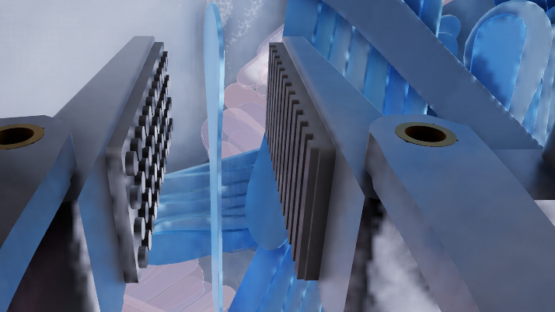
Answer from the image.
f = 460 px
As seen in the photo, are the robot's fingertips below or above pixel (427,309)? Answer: Above
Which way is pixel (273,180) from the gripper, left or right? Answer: Right
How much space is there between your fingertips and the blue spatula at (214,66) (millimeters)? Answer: 39 mm
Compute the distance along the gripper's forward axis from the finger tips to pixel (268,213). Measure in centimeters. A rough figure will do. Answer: 3 cm
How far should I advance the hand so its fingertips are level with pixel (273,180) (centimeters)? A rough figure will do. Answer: 3 cm
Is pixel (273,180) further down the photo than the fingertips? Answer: Yep
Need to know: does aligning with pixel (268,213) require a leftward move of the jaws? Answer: Nope
